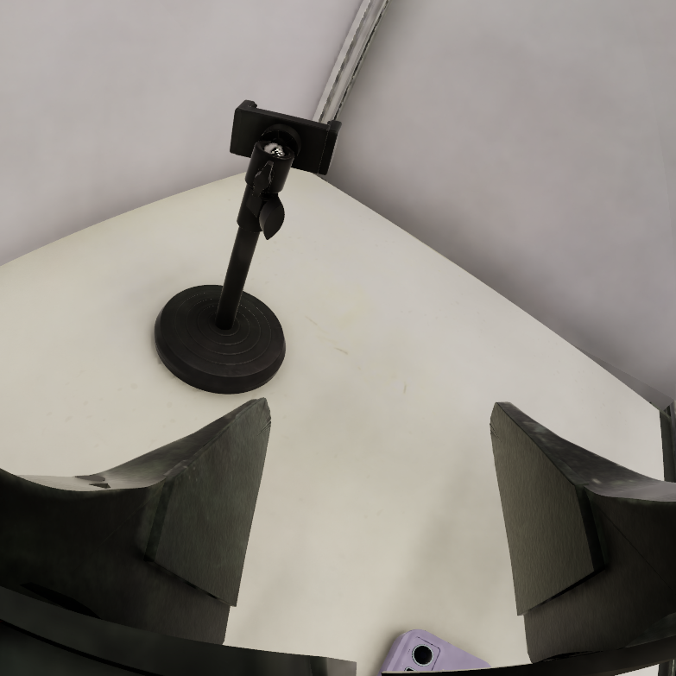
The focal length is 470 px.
The black phone stand located at 225,349 has a depth from the camera of 36.2 cm.
With the surface at 50,211 set to zero depth, the surface at 534,110 sits at 16.4 cm.
The camera sees the surface at 159,354 at a depth of 35.3 cm.
Measured from the camera, the surface at 404,472 is 36.1 cm away.
The black phone stand located at 225,349 lies at a distance from the surface at 404,472 of about 17.2 cm.
A string stretched from the surface at 159,354 to the surface at 149,622 would measure 30.3 cm.
The surface at 44,629 lies at roughly 2.6 cm from the camera.
The surface at 149,622 lies at roughly 7.3 cm from the camera.
